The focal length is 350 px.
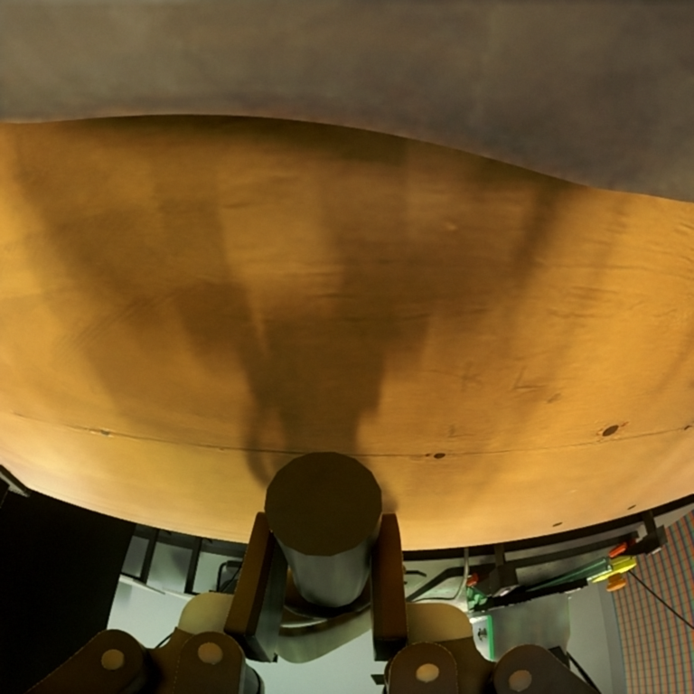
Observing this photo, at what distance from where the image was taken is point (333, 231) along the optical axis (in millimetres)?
69

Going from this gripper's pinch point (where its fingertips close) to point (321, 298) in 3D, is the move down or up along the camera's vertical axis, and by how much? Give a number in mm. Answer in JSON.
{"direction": "up", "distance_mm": 63}

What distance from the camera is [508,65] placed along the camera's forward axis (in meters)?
0.016

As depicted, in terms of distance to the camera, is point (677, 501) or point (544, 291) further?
point (677, 501)

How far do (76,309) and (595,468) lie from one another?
0.749 feet

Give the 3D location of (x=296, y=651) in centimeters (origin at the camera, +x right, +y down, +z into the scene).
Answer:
(-1.5, 8.9, 7.6)

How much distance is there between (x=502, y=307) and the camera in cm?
8.0

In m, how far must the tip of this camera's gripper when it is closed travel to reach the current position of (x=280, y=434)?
0.042

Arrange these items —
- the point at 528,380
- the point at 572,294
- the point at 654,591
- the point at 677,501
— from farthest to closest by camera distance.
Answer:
1. the point at 654,591
2. the point at 677,501
3. the point at 528,380
4. the point at 572,294

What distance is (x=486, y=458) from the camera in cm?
12.9

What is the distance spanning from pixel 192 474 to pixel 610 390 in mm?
180

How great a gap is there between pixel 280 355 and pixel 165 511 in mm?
179

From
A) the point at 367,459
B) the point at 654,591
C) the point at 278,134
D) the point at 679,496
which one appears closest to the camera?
the point at 278,134

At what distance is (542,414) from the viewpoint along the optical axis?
11.0 centimetres

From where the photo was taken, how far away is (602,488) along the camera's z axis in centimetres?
16.3

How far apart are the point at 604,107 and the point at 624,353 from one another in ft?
0.341

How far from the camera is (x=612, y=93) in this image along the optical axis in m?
0.014

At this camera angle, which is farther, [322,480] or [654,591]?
[654,591]

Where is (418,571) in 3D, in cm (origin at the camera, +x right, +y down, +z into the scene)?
(8.1, 25.5, 33.9)

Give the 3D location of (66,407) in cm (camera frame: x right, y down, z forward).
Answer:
(-12.4, 2.7, 12.0)

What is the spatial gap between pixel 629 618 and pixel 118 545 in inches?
61.66

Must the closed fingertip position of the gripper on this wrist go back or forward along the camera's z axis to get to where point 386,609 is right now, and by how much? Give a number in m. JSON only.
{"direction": "back", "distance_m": 0.032}

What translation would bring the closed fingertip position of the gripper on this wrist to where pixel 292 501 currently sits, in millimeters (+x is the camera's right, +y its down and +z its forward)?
(-6, -19, -19)

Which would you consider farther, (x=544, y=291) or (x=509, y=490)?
(x=509, y=490)

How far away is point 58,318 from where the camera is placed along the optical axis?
0.086 metres

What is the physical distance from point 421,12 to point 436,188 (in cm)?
5.2

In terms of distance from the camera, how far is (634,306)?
0.077 m
